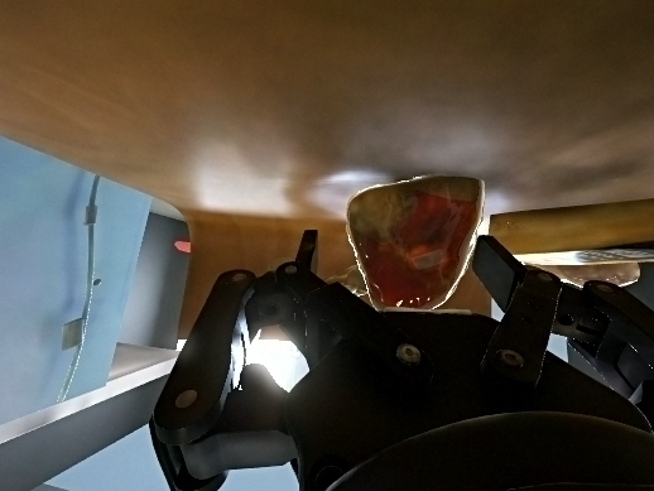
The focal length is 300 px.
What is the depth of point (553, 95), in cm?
6.9
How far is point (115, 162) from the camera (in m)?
0.146
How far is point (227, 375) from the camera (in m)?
0.071
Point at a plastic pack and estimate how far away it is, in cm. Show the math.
Location: (437, 244)
Edges: (346, 217), (470, 258)
Span in pixels = √((470 - 346)² + (258 - 217)²) = 131 px
True span ≈ 6.2 cm
Distance = focal length · true span / span in pixels = 300 · 6.2 / 131 = 14.2 cm
